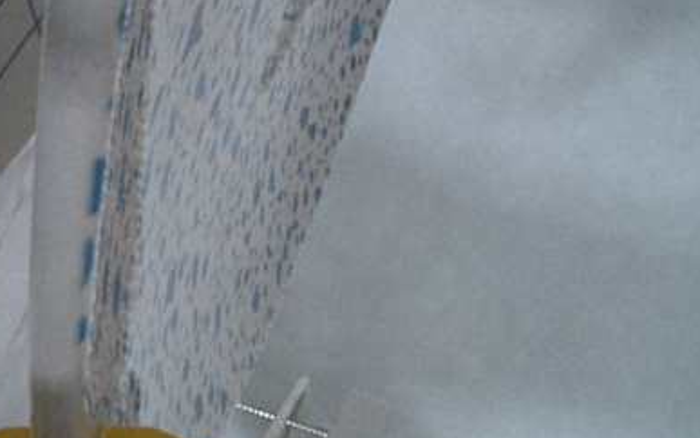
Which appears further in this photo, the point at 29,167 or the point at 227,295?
the point at 29,167

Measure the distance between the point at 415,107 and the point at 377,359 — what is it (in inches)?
4.65

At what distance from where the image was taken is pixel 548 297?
0.544 metres

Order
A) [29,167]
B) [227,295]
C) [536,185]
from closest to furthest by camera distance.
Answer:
[227,295] < [29,167] < [536,185]

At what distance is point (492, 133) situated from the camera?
21.10 inches

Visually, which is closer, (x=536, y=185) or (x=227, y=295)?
(x=227, y=295)

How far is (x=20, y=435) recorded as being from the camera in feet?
0.339

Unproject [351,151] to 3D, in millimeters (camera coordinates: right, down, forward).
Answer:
(1, -31, 547)

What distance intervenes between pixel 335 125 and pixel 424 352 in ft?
1.024

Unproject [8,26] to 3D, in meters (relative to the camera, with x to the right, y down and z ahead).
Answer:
(-0.067, -0.038, 0.231)

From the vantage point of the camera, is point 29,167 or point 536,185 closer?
point 29,167

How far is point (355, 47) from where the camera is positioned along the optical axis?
261 mm

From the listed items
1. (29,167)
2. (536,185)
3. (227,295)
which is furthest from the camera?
(536,185)

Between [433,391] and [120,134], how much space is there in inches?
18.71

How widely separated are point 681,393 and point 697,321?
3.3cm

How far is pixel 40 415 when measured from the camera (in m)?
0.074

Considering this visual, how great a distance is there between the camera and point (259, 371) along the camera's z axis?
1.875 feet

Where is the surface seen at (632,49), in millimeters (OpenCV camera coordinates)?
(118, -71, 521)

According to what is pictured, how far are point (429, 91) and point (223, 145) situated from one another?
373mm

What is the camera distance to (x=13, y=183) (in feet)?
1.053

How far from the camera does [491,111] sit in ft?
1.754

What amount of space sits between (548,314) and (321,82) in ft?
1.059

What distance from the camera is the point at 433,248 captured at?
54.8 centimetres
